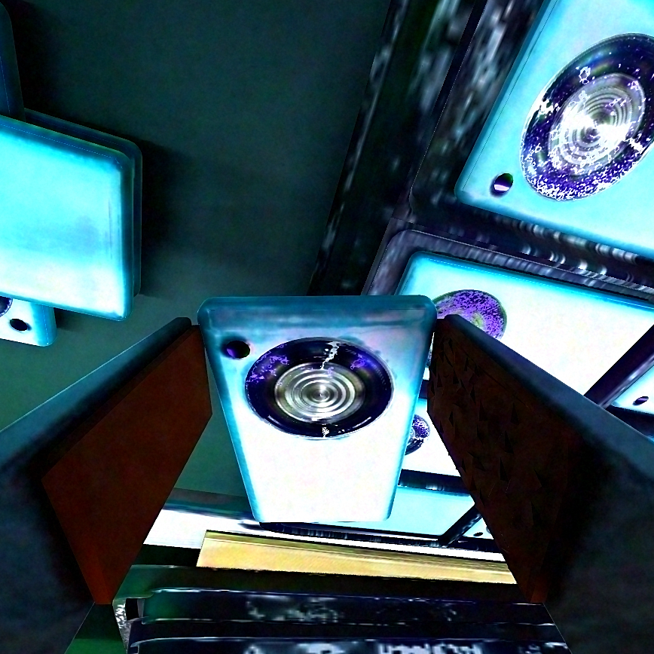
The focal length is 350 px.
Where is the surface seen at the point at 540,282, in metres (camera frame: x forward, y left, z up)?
(0.128, -0.077, 0.016)

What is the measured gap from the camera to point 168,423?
6.4 centimetres

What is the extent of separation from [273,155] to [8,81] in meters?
0.067

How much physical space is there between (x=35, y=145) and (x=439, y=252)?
12.0 cm

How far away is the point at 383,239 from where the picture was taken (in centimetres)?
11.1

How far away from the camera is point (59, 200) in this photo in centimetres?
9.5

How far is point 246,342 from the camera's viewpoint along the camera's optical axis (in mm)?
82

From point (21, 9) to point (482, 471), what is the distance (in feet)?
0.486

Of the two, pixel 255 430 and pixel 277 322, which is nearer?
pixel 277 322

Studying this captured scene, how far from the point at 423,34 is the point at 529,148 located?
0.042 m

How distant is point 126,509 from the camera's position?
5.0cm

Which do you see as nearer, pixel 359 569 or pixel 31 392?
pixel 31 392

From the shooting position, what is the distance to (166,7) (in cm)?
8.9

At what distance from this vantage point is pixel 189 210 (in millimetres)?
119

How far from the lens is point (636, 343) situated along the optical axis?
15.3cm

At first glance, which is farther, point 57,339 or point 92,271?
point 57,339

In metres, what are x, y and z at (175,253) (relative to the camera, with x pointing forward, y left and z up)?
(0.128, 0.055, 0.027)
